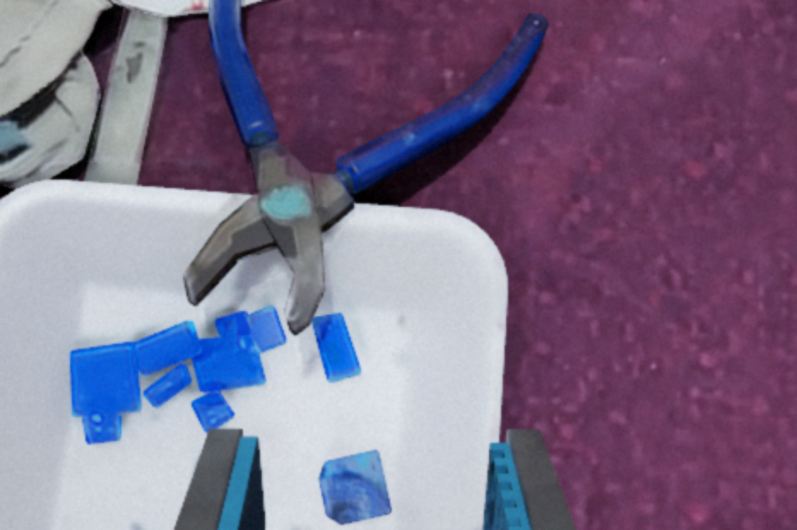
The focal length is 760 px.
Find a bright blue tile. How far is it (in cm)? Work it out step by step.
Position in the image: (115, 378)
Edges: (101, 345), (107, 413)
Apparent size = √((107 − 101)² + (413 − 345)²) = 68 px
True size ≈ 2.1 cm
Depth = focal length × true size / apparent size = 760 × 2.1 / 68 = 23.5 cm
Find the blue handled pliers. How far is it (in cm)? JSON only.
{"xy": [281, 216], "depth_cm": 21.6}
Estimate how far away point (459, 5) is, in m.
0.263
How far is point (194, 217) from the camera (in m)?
0.228
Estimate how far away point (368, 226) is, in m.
0.226
